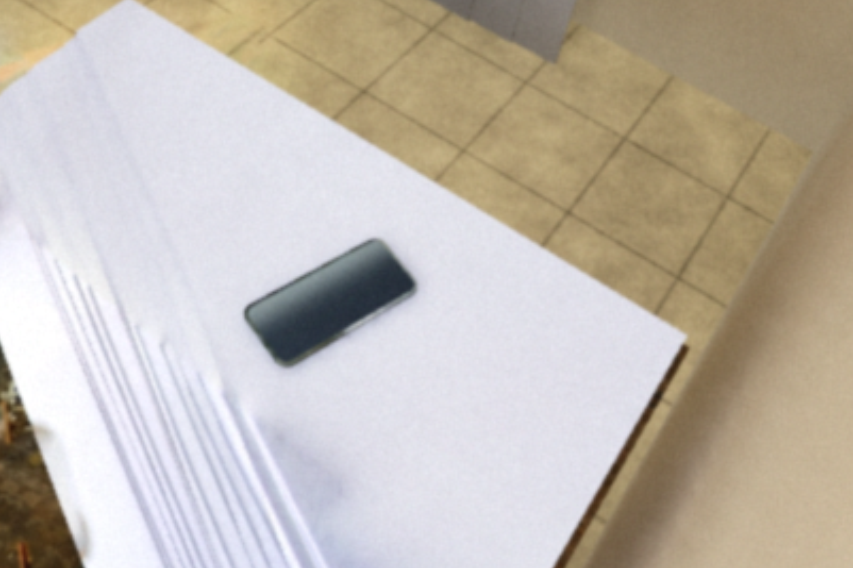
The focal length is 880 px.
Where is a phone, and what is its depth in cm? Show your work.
Position in the image: (360, 281)
Edge pixels: (259, 342), (399, 260)
Apparent span = sqrt((399 - 259)**2 + (342 - 260)**2) = 162 px
Physical span ~ 16.8 cm
Distance from the camera = focal length * physical span / apparent span = 880 * 16.8 / 162 = 91.3 cm
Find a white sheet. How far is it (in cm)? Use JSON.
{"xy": [130, 220], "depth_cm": 93.8}
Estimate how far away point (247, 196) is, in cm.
97.1
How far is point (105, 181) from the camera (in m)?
0.961
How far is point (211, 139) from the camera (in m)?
1.007
